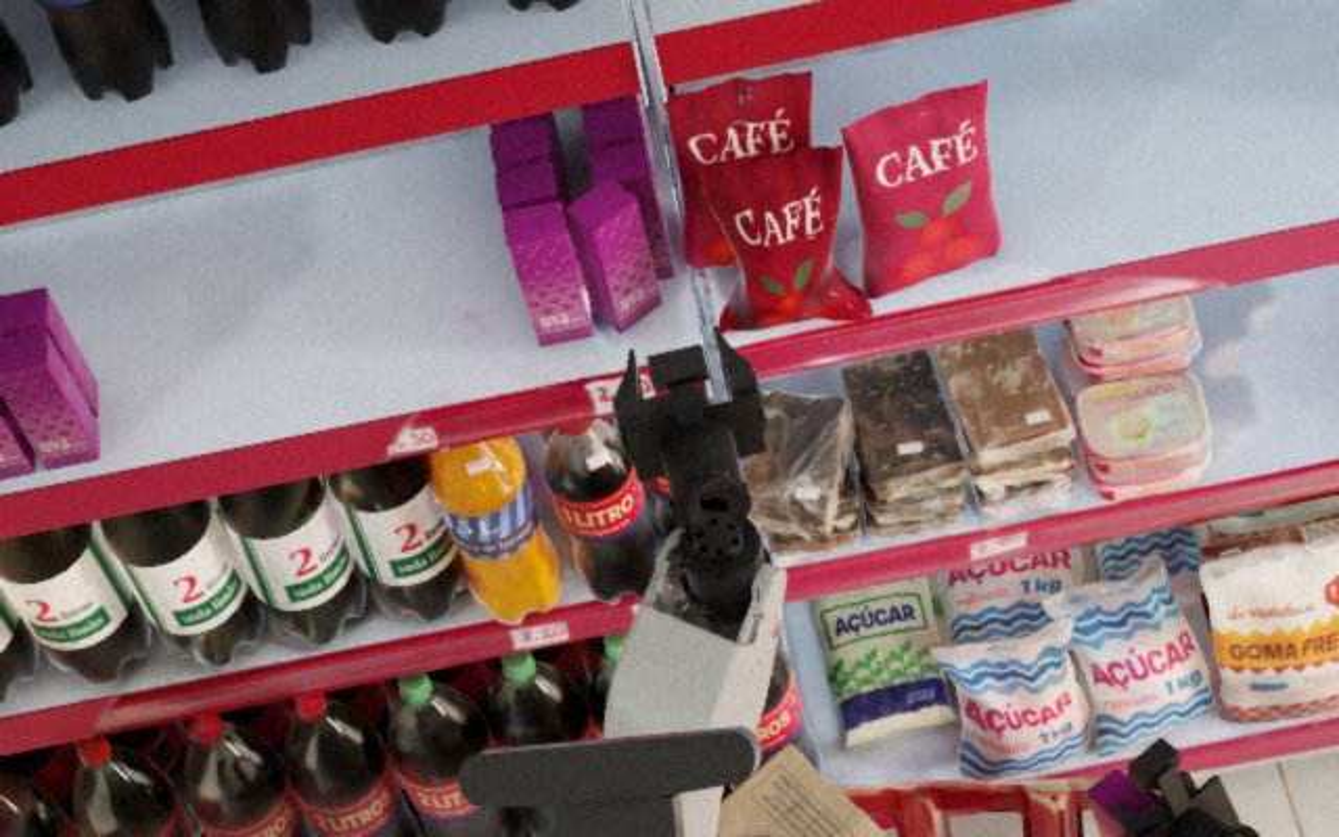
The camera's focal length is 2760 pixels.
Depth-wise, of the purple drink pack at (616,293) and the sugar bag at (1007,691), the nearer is the purple drink pack.
